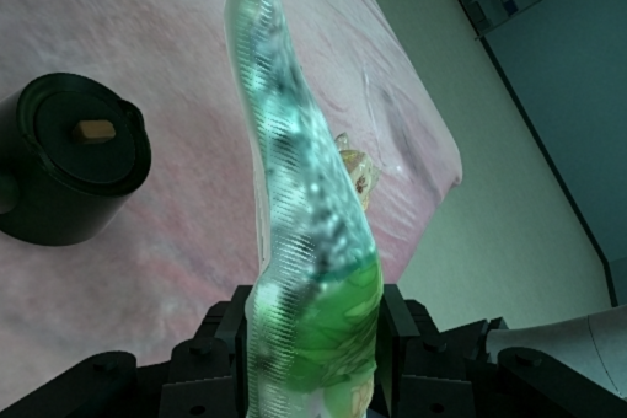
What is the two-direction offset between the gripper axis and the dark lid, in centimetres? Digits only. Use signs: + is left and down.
+12.6, -3.2
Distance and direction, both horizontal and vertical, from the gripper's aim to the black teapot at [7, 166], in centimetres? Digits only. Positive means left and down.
+16.0, -3.0
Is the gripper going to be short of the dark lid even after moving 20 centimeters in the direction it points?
Nope
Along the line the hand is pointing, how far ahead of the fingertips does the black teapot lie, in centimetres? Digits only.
12.0
